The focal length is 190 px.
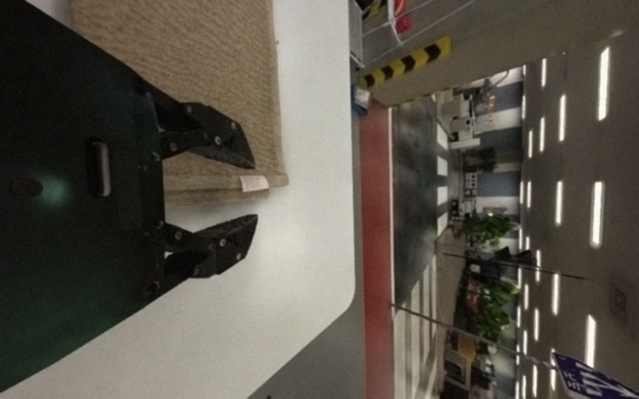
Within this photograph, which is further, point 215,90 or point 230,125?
point 215,90

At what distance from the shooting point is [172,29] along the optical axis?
0.159 meters

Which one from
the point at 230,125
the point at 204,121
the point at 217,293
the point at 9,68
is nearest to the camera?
the point at 9,68

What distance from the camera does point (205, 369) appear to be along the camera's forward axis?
188 mm

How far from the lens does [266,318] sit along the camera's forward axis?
24.1 cm

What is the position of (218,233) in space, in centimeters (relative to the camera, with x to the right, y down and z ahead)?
(-7.1, 2.4, 12.9)

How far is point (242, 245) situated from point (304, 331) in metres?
0.224

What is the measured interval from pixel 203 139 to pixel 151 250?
7.0cm

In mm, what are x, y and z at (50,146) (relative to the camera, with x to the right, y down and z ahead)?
(-61, -12, 42)

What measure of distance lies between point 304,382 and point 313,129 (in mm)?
1856

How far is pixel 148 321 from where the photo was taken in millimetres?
156

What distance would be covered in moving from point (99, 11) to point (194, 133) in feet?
0.410

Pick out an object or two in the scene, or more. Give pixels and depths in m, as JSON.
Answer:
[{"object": "blue bin", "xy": [360, 102], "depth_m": 1.845}, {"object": "rack", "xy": [389, 7], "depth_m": 1.401}]

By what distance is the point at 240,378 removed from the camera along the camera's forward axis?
0.709ft

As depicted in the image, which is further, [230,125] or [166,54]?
[166,54]

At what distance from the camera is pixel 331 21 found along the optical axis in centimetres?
33.2

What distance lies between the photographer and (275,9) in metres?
0.245

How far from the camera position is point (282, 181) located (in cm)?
23.1
